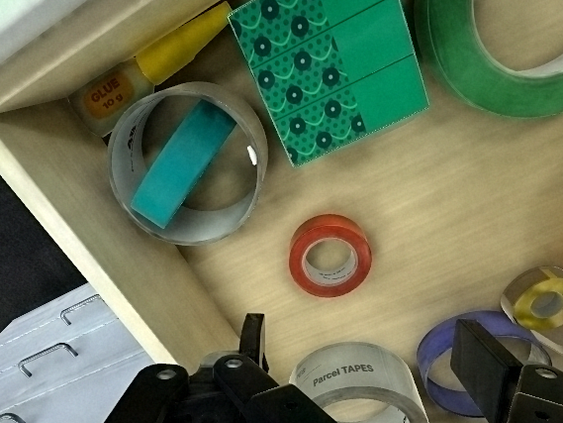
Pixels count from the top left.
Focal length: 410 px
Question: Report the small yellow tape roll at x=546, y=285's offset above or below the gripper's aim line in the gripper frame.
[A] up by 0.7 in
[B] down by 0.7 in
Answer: B

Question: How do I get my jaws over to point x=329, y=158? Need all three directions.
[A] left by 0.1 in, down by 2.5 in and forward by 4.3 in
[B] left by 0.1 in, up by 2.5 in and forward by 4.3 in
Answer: B

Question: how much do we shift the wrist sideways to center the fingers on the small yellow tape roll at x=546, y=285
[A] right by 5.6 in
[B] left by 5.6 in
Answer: A

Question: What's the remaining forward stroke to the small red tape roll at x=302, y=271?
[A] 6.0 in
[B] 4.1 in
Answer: B

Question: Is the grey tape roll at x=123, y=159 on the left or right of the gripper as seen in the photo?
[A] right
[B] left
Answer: B

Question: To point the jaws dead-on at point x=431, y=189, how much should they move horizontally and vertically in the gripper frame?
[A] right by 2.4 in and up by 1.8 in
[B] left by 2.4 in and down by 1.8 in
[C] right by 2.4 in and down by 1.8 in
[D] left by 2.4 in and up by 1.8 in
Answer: A

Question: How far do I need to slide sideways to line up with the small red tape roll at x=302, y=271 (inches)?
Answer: Left by 0.7 in.

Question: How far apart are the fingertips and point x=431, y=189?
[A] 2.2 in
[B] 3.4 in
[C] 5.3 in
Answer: C

